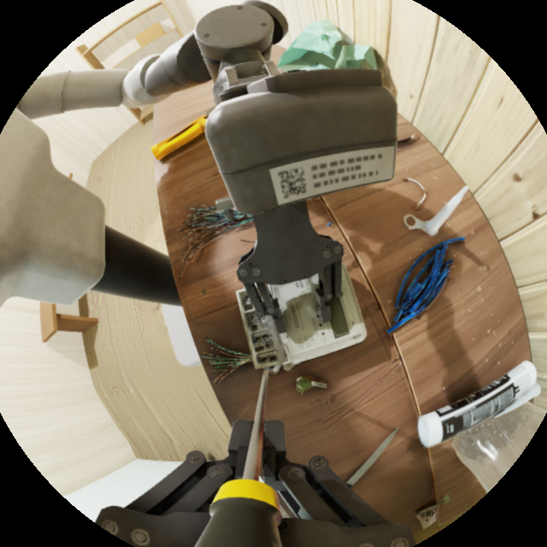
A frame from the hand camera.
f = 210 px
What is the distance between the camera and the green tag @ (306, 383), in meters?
approx. 0.220 m

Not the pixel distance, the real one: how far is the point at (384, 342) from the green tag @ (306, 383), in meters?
approx. 0.120 m

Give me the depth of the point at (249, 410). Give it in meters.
approx. 0.237 m

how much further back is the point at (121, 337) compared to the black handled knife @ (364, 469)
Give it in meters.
approx. 0.993 m

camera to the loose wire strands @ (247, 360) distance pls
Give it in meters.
approx. 0.237 m

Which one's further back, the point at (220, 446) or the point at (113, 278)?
the point at (220, 446)

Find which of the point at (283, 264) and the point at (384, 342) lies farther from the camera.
the point at (384, 342)

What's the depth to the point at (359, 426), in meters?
approx. 0.221 m

